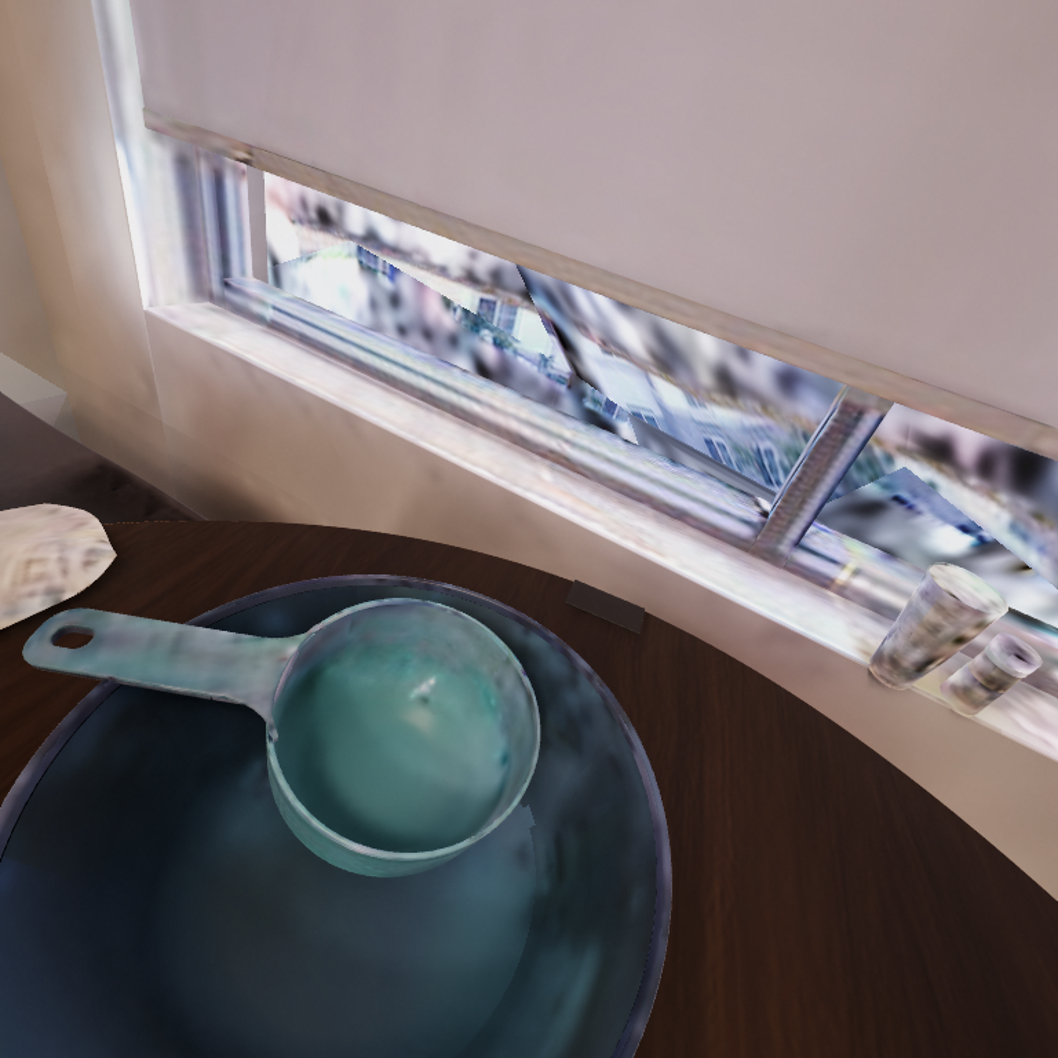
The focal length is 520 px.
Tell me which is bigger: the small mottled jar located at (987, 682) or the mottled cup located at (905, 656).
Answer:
The mottled cup
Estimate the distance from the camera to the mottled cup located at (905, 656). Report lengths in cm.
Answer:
63.2 cm
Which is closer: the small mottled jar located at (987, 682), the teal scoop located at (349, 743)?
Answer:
The teal scoop
